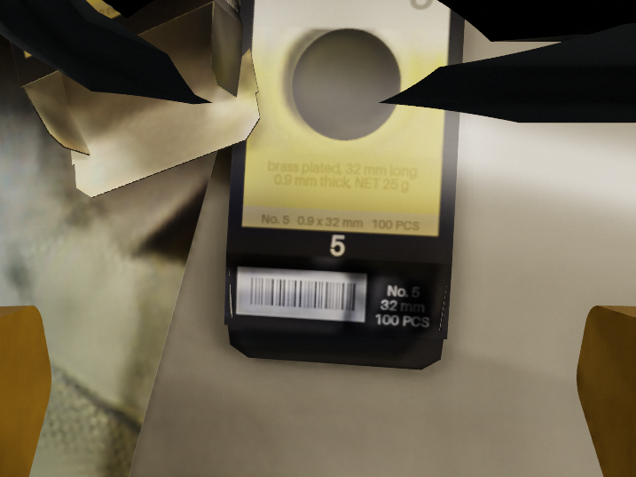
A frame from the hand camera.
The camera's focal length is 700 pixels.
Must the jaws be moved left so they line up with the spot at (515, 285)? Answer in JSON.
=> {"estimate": false}
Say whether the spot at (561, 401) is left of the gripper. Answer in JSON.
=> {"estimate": false}
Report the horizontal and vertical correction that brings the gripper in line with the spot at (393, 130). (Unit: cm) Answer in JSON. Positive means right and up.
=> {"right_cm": 1.9, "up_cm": 1.2}
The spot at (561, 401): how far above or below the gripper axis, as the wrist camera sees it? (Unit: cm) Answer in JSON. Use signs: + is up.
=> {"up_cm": -4.8}
